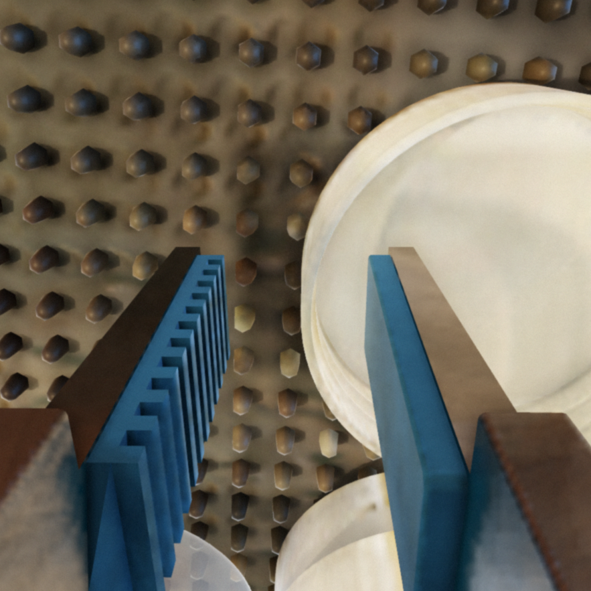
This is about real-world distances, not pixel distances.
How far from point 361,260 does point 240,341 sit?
0.103 feet

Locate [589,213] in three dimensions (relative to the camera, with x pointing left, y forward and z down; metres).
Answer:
(-0.048, 0.098, -0.013)

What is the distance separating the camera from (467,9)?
0.313 ft

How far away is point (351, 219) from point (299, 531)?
0.07m

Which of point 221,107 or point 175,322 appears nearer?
point 175,322

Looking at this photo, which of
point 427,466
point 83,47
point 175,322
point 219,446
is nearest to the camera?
point 427,466

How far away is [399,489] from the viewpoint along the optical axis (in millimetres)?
53

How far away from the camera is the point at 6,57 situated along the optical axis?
0.10 metres

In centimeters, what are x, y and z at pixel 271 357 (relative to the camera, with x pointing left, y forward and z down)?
(0.5, 12.0, 1.3)

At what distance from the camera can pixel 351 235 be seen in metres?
0.10

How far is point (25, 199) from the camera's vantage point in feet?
0.35

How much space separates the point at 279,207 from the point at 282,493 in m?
0.07

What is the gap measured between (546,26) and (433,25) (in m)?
0.02

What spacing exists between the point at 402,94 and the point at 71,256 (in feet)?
0.22

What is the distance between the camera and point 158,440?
0.160 ft

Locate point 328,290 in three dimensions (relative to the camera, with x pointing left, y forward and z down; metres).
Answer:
(-0.006, 0.104, -0.001)

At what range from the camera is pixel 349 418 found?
94 millimetres

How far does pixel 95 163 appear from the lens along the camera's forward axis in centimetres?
10.3

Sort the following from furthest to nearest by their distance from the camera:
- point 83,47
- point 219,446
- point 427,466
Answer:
1. point 219,446
2. point 83,47
3. point 427,466

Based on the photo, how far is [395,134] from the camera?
0.268 feet

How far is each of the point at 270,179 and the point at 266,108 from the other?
0.039 feet

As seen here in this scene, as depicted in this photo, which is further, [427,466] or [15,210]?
[15,210]

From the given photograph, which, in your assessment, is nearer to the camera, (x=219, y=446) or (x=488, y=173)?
(x=488, y=173)
